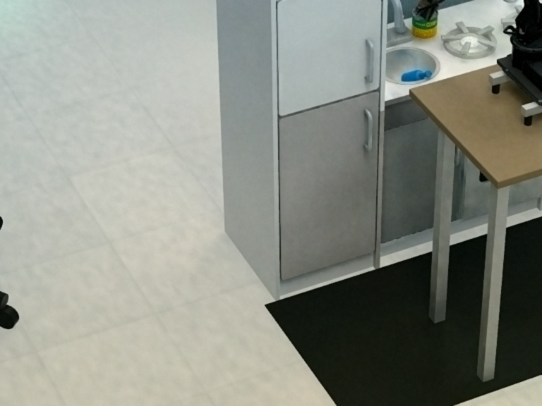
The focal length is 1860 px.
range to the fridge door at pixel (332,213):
449 cm.
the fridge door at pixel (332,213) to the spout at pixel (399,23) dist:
48 cm.
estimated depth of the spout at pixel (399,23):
444 cm.
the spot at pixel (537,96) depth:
411 cm.
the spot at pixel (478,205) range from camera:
471 cm.
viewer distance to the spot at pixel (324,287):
460 cm.
